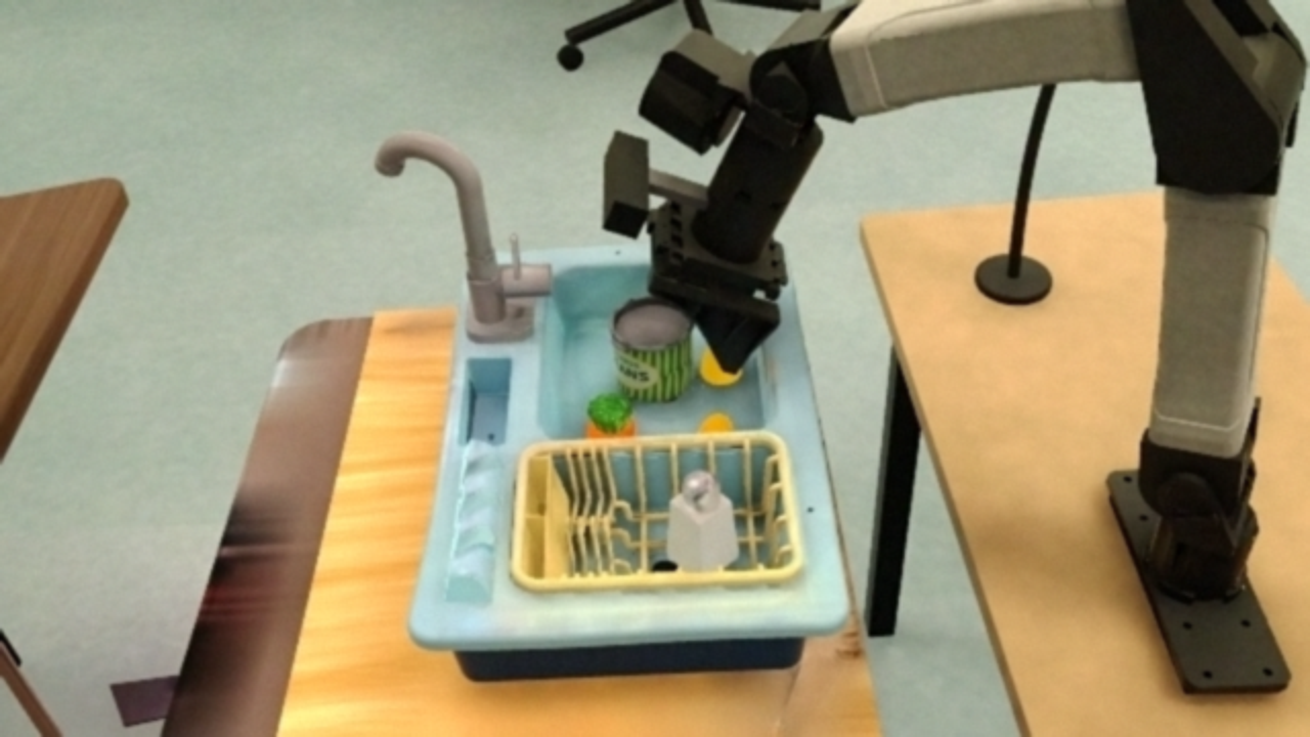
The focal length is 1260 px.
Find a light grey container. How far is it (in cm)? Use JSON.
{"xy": [707, 510], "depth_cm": 81.0}
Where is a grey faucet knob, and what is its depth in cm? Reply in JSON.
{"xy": [512, 287], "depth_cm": 94.6}
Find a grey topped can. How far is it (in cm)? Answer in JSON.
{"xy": [651, 377], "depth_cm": 97.0}
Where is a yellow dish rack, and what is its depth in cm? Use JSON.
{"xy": [537, 478], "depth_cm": 87.5}
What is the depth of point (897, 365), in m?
1.365
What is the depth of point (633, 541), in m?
0.883
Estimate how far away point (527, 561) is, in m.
0.813
